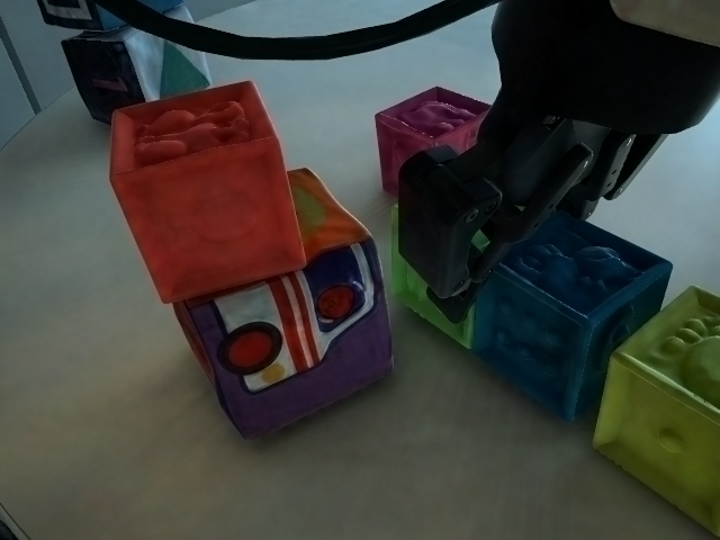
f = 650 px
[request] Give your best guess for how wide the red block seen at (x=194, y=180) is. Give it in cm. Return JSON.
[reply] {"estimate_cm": 5.4}
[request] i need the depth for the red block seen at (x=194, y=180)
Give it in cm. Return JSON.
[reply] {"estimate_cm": 21.5}
